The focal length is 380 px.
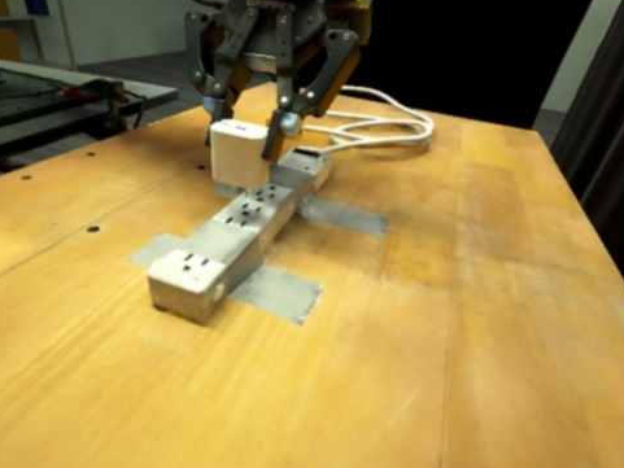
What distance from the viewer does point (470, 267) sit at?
1.098 ft

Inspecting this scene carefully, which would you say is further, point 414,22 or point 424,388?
point 414,22

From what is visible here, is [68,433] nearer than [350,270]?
Yes

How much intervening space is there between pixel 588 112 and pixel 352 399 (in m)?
0.684

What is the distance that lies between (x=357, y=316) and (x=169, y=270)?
0.132m

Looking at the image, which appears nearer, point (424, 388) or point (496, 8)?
point (424, 388)

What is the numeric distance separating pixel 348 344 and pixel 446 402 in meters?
0.066

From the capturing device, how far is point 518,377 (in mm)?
238

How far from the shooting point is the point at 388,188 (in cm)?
45.8

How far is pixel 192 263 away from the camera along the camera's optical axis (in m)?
0.253

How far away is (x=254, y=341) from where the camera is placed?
23.8 cm

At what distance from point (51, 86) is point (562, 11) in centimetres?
88.1

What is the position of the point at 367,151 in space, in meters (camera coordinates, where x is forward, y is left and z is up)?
(0.564, -0.083, 0.124)

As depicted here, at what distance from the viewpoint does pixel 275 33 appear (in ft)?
0.909

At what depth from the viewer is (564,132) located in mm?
722

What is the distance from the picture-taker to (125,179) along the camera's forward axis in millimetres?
402

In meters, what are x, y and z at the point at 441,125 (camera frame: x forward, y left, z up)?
(0.736, -0.252, 0.212)
